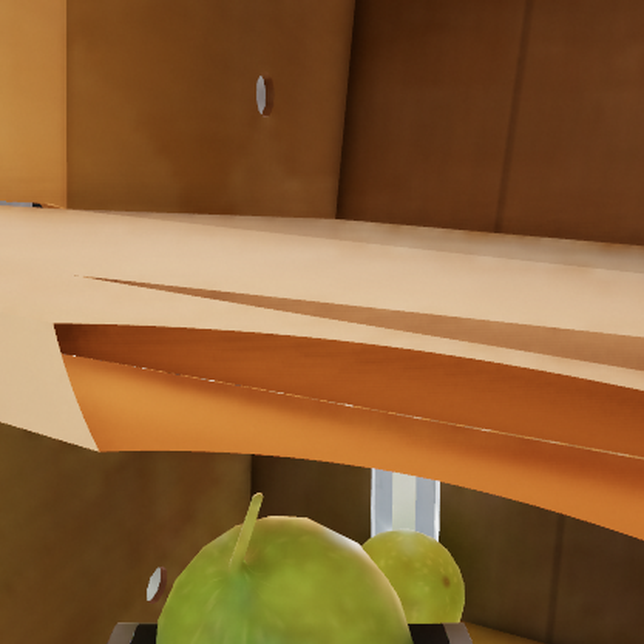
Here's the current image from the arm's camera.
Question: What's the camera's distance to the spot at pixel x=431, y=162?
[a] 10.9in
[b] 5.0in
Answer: a

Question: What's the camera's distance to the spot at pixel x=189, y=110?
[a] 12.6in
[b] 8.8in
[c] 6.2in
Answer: c

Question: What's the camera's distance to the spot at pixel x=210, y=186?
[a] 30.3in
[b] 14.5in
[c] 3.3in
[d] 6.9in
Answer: d

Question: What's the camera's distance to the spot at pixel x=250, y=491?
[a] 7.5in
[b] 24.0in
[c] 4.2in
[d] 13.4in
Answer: d

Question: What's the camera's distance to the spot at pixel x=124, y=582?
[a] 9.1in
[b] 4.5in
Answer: a

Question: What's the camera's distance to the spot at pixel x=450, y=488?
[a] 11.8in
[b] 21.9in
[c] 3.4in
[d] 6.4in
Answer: a

